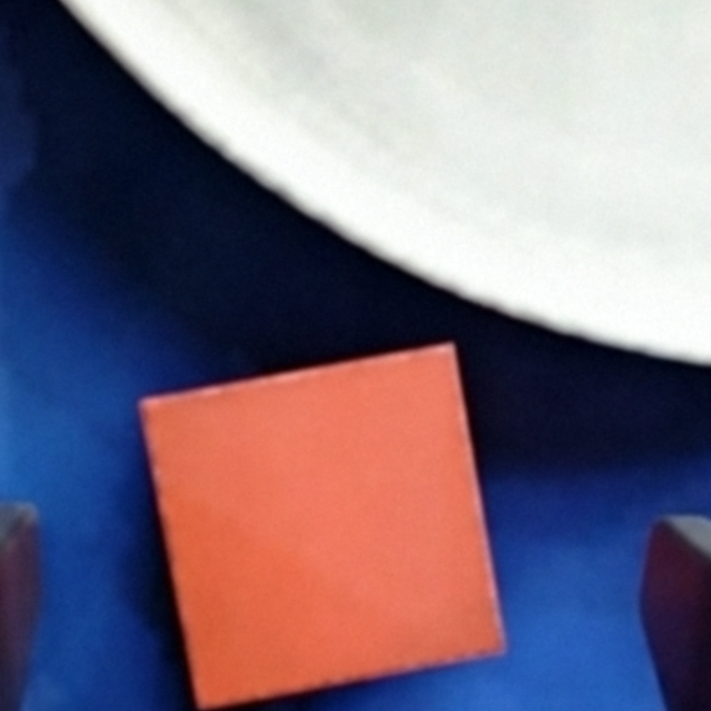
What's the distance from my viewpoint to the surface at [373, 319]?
14.1 cm
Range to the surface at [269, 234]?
14.0 cm
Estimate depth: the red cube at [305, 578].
11.2 cm
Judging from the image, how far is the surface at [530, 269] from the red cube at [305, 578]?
4.1 cm
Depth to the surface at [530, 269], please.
12.7 cm
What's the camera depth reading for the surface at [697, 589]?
9.8 cm
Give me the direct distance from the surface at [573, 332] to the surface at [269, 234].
4.2 cm
